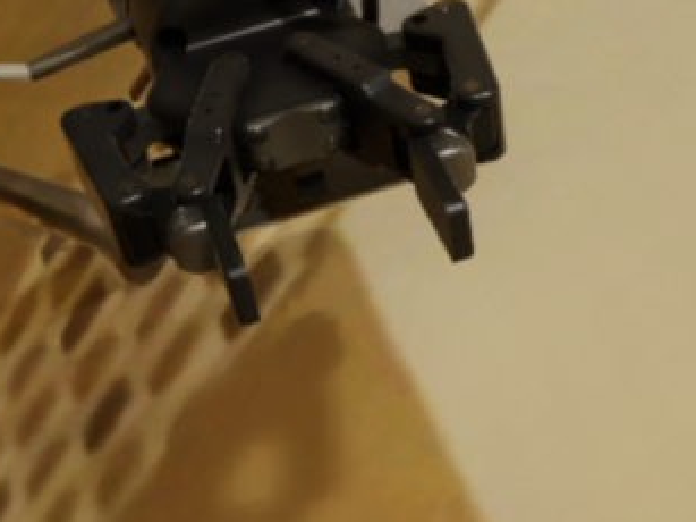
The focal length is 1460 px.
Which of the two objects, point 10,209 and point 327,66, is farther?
point 10,209

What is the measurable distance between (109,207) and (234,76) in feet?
0.211

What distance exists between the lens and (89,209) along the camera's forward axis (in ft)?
3.021

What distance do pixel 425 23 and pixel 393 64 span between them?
0.063 feet

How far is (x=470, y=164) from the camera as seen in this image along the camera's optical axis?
44.3 centimetres

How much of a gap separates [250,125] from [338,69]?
0.033 metres

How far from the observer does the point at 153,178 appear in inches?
22.56

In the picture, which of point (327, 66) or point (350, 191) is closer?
point (327, 66)

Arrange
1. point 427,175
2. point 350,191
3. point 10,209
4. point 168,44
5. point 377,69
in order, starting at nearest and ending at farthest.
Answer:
point 427,175 < point 377,69 < point 168,44 < point 350,191 < point 10,209

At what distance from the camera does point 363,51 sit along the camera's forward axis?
1.581 ft

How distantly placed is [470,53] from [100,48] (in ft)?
0.476

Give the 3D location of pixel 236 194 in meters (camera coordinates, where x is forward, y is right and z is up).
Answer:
(0.465, -0.035, 0.021)

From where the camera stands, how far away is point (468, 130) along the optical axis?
447 millimetres

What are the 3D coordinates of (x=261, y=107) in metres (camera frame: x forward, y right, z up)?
(0.466, -0.028, 0.049)

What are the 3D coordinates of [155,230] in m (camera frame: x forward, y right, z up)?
(0.443, -0.059, 0.009)

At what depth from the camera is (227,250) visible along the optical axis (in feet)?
1.363

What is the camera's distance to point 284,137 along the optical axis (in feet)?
1.535

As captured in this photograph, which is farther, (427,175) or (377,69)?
(377,69)

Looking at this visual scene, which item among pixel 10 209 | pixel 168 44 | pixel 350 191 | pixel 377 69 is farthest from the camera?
pixel 10 209

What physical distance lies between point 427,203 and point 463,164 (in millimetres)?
16

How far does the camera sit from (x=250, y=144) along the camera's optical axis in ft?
1.524

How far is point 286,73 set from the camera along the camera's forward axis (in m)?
0.478
